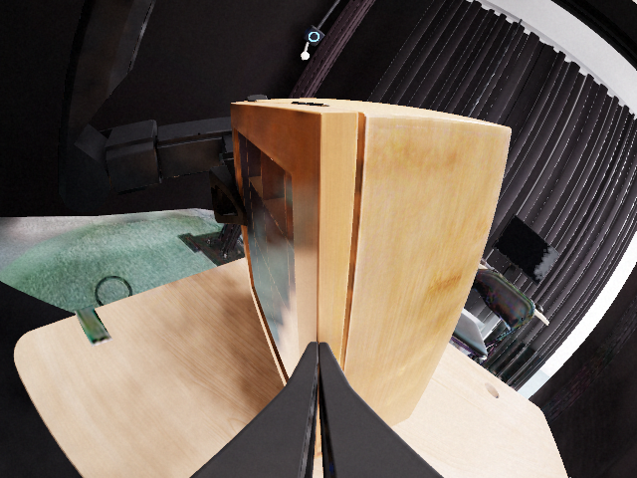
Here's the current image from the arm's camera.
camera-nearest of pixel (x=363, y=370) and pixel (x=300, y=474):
Pixel (x=300, y=474).
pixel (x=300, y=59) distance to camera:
1254mm.
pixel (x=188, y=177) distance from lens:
1241mm.
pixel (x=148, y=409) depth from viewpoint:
159mm.
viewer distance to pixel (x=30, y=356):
120mm.
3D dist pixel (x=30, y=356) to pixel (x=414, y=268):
261mm.
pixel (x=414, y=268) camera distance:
104mm.
